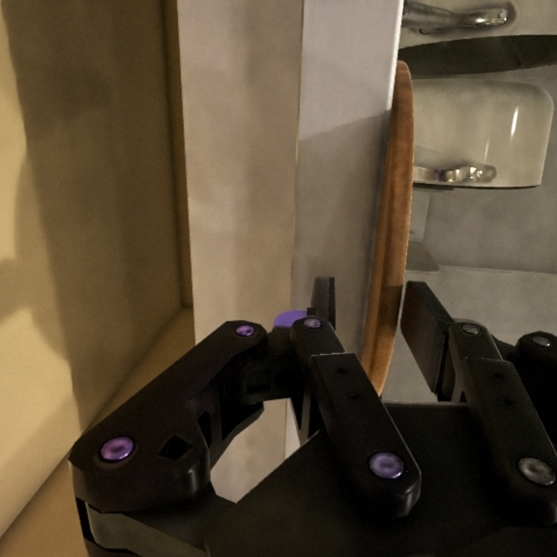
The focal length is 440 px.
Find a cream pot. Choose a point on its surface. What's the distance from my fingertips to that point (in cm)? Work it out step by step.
Where the fingertips would meet: at (368, 300), depth ≈ 17.3 cm
Cream pot: at (451, 148), depth ≈ 51.7 cm
Ahead = object depth - fingertip depth = 51.7 - 17.3 = 34.4 cm
Right of the fingertips ≈ 13.8 cm
Down from the fingertips ≈ -16.3 cm
Straight-line distance = sqrt(ahead^2 + right^2 + down^2) = sqrt(34.4^2 + 13.8^2 + (-16.3)^2) = 40.5 cm
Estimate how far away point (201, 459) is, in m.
0.08
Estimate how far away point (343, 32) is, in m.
0.16
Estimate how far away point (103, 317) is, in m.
0.32
